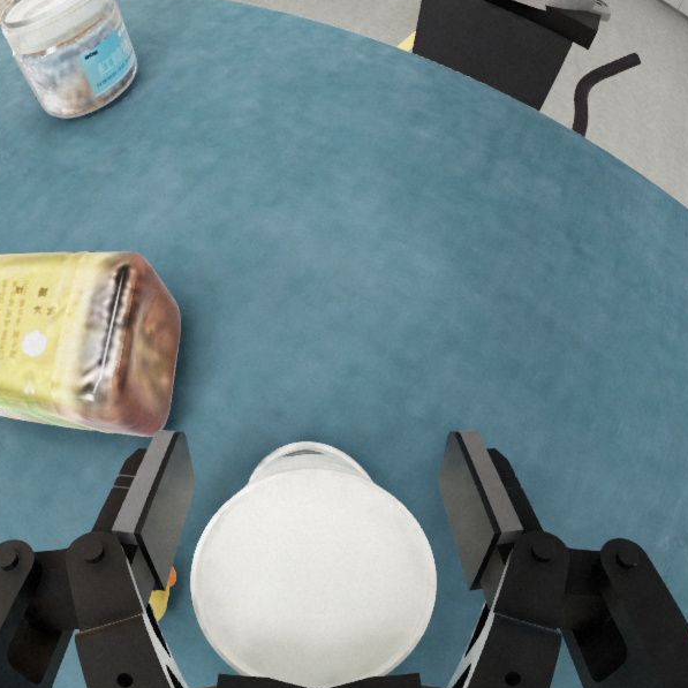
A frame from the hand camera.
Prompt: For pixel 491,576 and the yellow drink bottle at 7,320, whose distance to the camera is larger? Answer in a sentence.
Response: I'd go with the yellow drink bottle at 7,320.

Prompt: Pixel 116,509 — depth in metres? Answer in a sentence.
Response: It's roughly 0.085m from the lens.

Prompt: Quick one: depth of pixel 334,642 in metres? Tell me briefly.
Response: Maybe 0.081m.

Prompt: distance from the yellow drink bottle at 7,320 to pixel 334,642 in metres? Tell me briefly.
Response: Roughly 0.137m.

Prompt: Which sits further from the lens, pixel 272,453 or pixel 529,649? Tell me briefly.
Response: Pixel 272,453, by depth.

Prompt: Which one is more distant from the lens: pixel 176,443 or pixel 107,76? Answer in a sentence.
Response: I think pixel 107,76.

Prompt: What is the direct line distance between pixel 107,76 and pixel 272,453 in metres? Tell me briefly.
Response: roughly 0.237m

